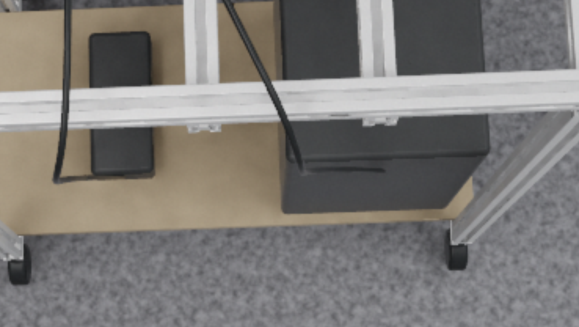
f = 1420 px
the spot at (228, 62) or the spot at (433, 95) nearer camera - the spot at (433, 95)
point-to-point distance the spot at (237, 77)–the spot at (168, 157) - 0.10 m
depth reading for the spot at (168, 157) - 1.38 m
